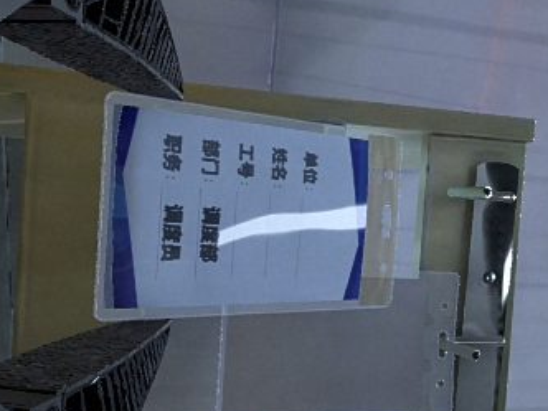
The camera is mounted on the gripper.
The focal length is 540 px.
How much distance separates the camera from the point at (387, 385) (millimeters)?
about 262 mm
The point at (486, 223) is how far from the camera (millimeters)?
about 279 mm
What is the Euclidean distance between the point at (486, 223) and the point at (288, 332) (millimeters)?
about 120 mm
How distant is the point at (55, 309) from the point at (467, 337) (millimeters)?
about 201 mm
